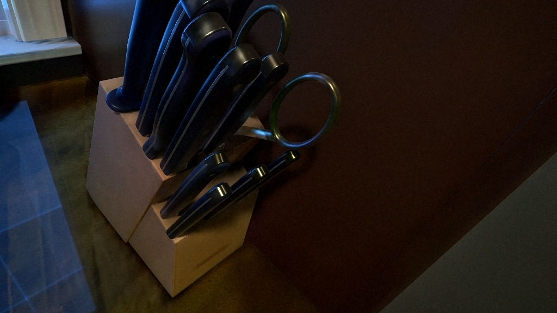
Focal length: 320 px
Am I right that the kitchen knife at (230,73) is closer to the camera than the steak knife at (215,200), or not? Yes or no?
yes
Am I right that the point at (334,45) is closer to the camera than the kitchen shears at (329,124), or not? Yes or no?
no
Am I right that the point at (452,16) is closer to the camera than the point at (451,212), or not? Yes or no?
yes
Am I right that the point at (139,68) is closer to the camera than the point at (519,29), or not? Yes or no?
no
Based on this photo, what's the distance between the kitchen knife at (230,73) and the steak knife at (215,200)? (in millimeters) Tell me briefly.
Straight line: 84 mm.
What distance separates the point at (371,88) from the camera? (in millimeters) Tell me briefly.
I'd say 226 mm.
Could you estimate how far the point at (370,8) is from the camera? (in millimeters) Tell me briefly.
It's roughly 206 mm from the lens.
